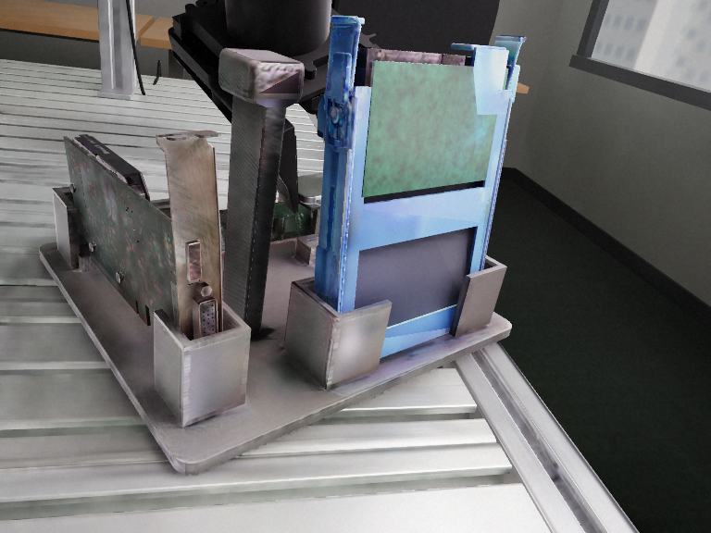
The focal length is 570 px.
The depth at the grey parts holder tray at pixel (280, 335) is 30.5 cm.
The 3D distance between the gpu at pixel (137, 259) and the hard drive at pixel (429, 214) comes to 14.1 cm.
From the lens, point (324, 260) is about 26.4 cm away.
